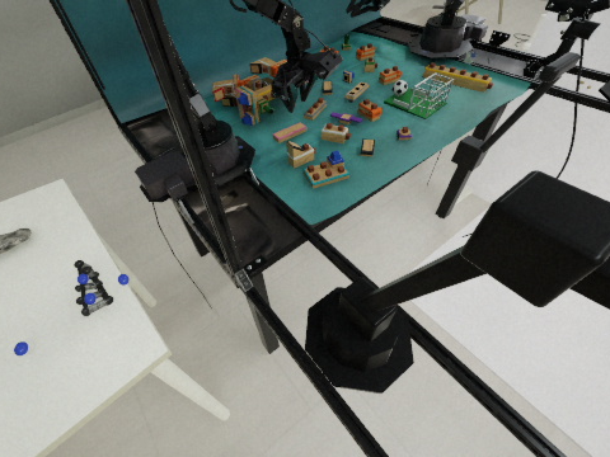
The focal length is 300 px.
the toy soccer goal at (407, 102) / the surface at (526, 264) distance = 894 mm
the white-edged toy block at (338, 132) z distance from camera = 821 mm
the surface at (347, 81) z distance from camera = 1058 mm
distance the surface at (381, 343) to the white-edged toy block at (338, 132) = 573 mm
the toy soccer goal at (407, 102) depth = 955 mm
distance from camera to the surface at (381, 343) = 417 mm
lens-to-surface at (558, 239) distance = 158 mm
which nearer the surface at (526, 264) or the surface at (388, 83) = the surface at (526, 264)
